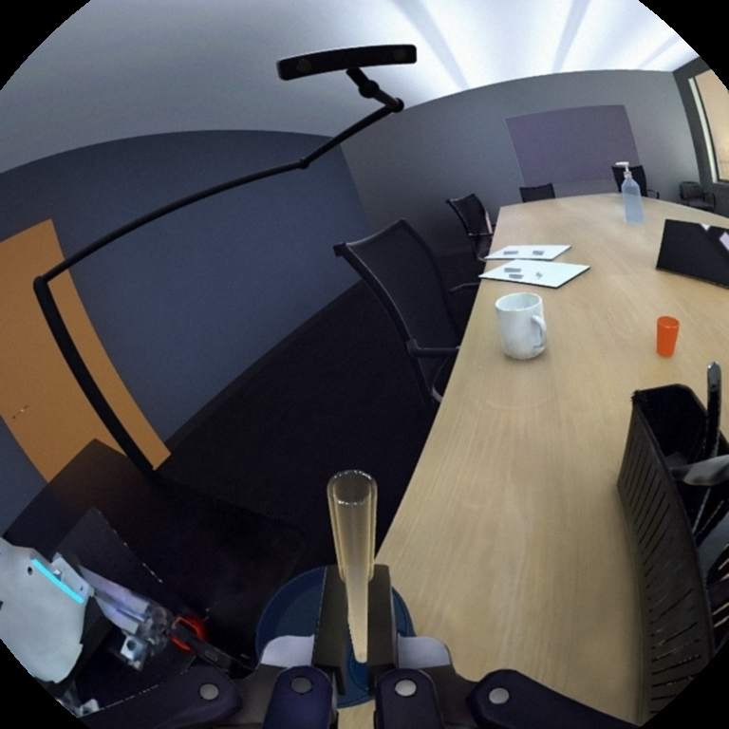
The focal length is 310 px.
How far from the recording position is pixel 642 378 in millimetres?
319

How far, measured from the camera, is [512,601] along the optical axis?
0.183 m

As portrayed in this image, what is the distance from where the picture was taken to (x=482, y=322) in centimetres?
64.4

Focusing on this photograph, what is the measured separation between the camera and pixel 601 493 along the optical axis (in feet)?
0.746

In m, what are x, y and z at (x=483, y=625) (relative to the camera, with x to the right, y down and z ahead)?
(0.093, 0.204, 0.174)

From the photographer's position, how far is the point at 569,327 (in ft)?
1.641

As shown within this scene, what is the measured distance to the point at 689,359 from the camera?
29.4 centimetres

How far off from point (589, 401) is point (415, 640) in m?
0.399

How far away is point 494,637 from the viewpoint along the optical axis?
0.161 metres

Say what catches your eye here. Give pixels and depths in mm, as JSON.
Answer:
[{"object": "white rectangular board", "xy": [553, 275], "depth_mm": 731}, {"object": "small orange cup", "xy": [670, 329], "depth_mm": 299}, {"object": "chair", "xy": [410, 306], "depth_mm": 967}, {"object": "thin metal utensil", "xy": [709, 437], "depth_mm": 98}, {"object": "clear straw", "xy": [354, 516], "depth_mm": 54}, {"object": "white mug", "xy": [519, 317], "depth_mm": 433}]

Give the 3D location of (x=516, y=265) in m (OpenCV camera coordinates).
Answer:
(0.498, -0.324, 0.909)

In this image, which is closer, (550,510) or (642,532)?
(642,532)

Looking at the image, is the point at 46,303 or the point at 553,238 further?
the point at 553,238

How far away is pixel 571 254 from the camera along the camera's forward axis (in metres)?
0.864

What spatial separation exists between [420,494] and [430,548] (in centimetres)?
7.1

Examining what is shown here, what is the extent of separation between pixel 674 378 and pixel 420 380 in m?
0.672

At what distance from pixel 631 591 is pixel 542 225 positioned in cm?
182.8

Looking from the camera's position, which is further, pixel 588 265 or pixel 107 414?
pixel 588 265
